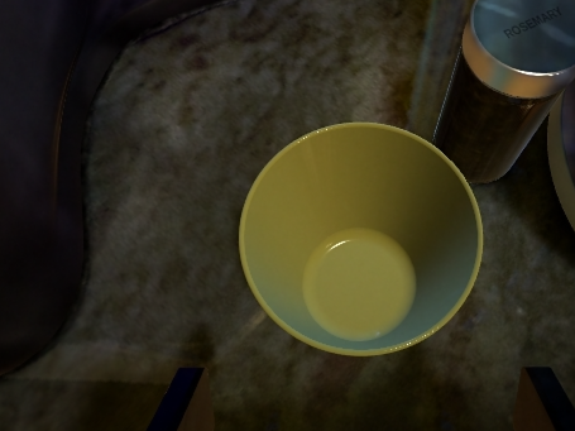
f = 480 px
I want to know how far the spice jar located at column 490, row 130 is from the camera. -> about 7 in
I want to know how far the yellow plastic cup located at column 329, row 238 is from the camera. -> about 9 in
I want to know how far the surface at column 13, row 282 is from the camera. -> about 9 in
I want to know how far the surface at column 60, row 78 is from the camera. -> about 10 in
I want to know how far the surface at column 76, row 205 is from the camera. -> about 10 in
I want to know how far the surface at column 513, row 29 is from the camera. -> about 6 in
